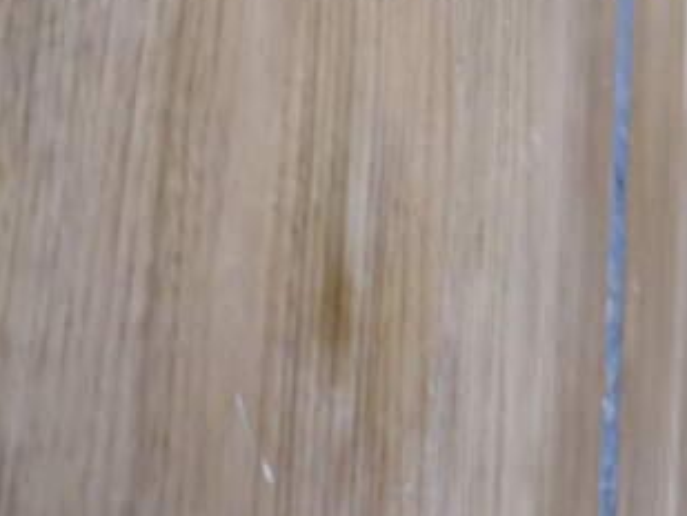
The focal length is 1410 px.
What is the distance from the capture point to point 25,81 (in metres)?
0.243

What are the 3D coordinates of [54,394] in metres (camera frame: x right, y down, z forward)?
(-0.050, 0.024, 0.244)

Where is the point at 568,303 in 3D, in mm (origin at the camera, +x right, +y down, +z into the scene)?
(78, 16, 487)

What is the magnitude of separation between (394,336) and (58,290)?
134 mm

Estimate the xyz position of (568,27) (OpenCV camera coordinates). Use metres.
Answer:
(0.079, -0.081, 0.499)

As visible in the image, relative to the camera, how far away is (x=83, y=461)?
0.249m

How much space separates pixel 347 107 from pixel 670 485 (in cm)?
31.5

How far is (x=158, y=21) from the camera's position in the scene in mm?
278

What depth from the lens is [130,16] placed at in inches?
10.63

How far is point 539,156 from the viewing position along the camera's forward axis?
0.467 meters

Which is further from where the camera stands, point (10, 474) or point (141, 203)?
point (141, 203)

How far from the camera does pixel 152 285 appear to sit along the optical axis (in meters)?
0.271

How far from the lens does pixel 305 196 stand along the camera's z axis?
1.070 ft

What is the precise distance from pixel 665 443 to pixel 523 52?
213 mm

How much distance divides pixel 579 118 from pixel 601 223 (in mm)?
43

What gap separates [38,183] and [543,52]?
266 millimetres

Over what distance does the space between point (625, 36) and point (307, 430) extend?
11.75 inches

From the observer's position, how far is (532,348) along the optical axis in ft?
1.488

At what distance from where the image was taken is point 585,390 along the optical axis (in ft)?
1.641
